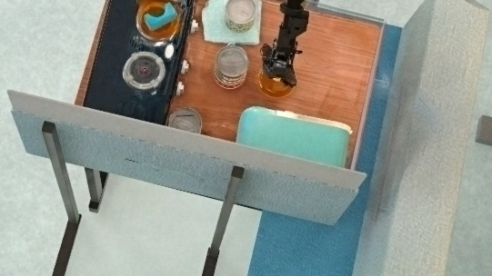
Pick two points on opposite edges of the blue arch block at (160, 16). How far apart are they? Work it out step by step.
Physical span ≈ 6.5 cm
Opposite edges: (146, 24), (174, 9)
Span in the image = √((174 - 146)² + (24 - 9)²) = 32 px
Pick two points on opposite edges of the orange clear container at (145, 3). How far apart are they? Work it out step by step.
Physical span ≈ 9.1 cm
Opposite edges: (138, 17), (180, 12)
Span in the image = √((180 - 138)² + (17 - 12)²) = 42 px
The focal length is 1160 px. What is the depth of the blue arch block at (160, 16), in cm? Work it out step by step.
Depth = focal length · physical span / span in the image = 1160 · 6.5 / 32 = 235.6 cm
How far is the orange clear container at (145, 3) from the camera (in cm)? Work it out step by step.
Depth = focal length · physical span / span in the image = 1160 · 9.1 / 42 = 251.3 cm
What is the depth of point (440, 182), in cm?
226.5
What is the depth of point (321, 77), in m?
2.442
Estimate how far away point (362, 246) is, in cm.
247.4
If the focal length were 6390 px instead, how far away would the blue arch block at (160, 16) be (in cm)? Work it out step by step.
Depth = focal length · physical span / span in the image = 6390 · 6.5 / 32 = 1298.0 cm
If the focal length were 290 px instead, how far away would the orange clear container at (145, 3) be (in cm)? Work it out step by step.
Depth = focal length · physical span / span in the image = 290 · 9.1 / 42 = 62.8 cm
